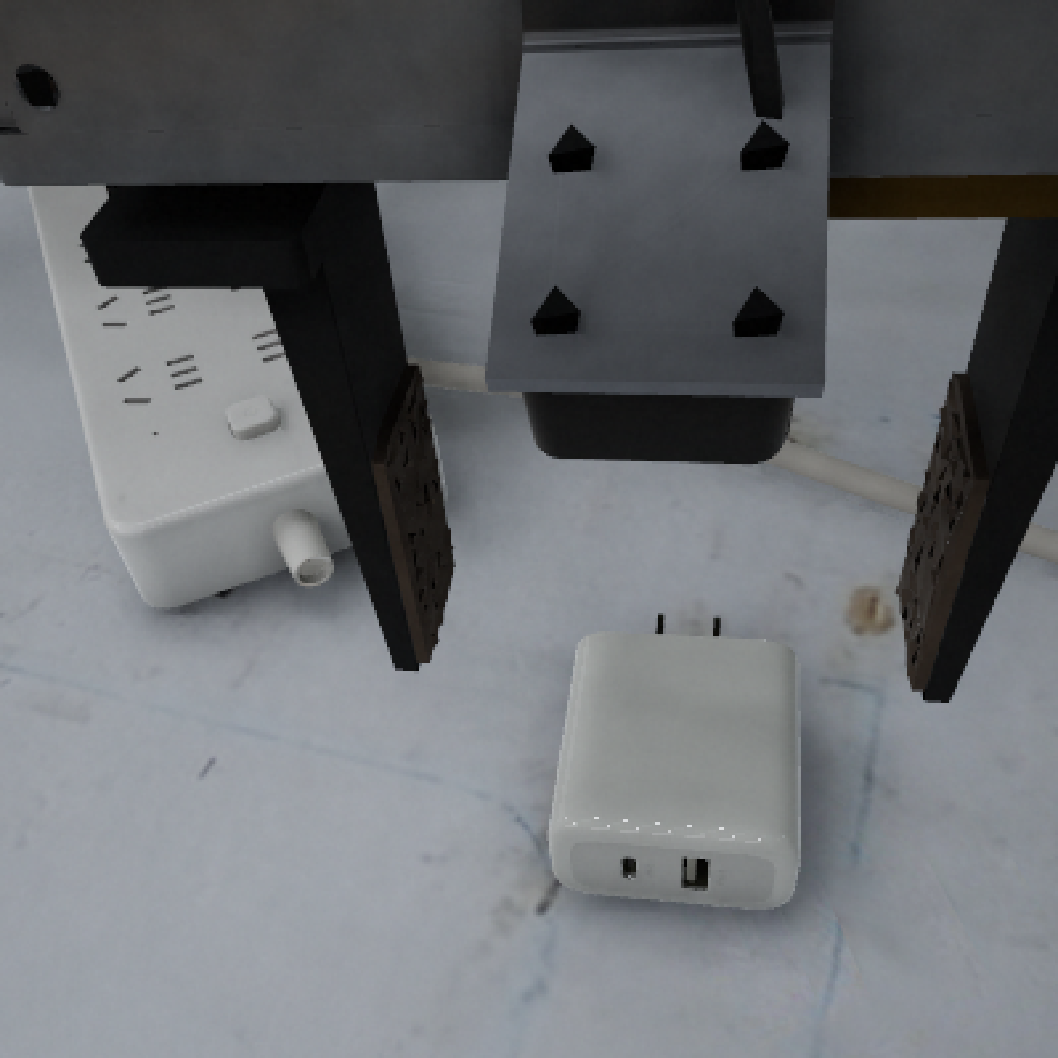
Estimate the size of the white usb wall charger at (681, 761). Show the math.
Real size ≈ 5.4 cm
Endpoints: (669, 901), (693, 636)
Size in pixels = √((693 − 669)² + (901 − 636)²) = 266 px
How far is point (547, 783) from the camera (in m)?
0.24
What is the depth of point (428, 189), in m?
0.42
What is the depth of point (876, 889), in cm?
21.9
